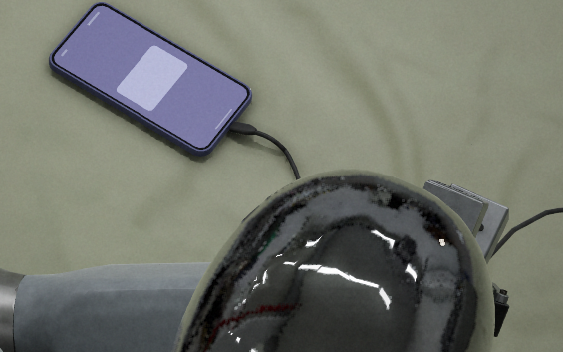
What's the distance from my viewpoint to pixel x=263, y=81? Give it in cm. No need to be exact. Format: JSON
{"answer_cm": 220}

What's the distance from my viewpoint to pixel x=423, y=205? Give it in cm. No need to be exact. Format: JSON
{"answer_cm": 108}

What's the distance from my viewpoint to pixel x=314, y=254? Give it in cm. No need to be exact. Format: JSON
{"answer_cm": 104}

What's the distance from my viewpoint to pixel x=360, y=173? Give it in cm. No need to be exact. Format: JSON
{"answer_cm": 109}

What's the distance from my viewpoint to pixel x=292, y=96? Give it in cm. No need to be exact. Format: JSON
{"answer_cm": 220}

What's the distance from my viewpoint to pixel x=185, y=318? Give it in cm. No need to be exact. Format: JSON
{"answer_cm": 108}

